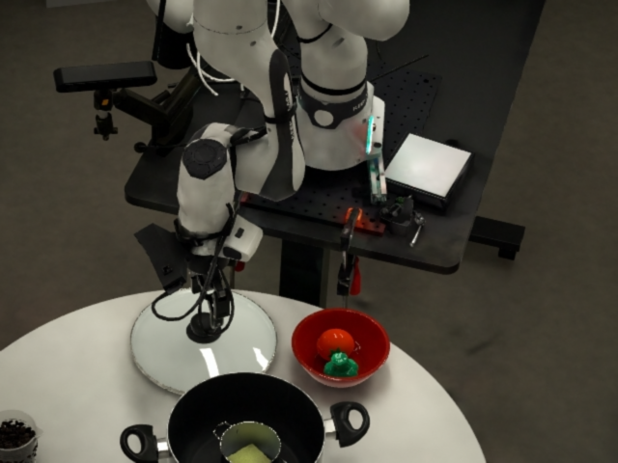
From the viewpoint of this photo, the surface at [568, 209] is 4.40 m away.
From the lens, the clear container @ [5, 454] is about 2.72 m away.
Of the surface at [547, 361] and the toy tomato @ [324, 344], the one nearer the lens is the toy tomato @ [324, 344].
